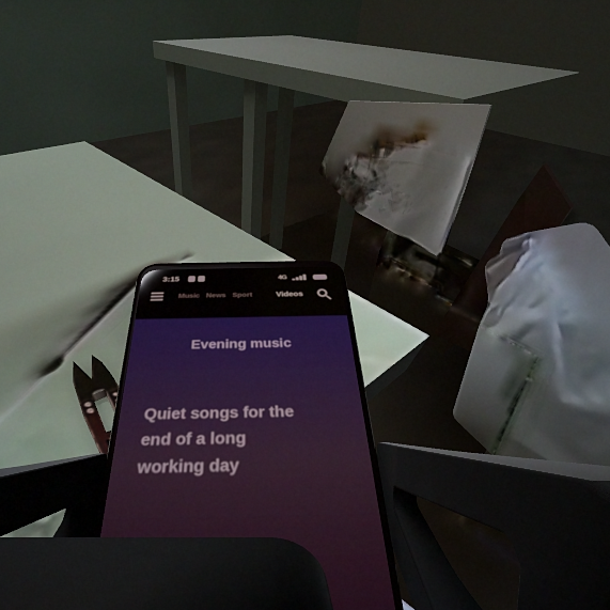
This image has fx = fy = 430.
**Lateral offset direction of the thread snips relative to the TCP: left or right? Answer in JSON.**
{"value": "left"}

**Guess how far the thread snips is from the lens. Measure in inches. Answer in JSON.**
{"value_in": 8.9}

